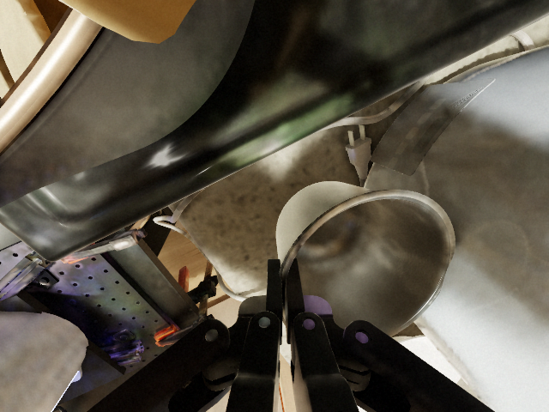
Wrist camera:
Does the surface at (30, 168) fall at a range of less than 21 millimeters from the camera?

nope

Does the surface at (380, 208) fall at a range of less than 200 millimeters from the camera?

yep

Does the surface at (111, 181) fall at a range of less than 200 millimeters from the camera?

yep

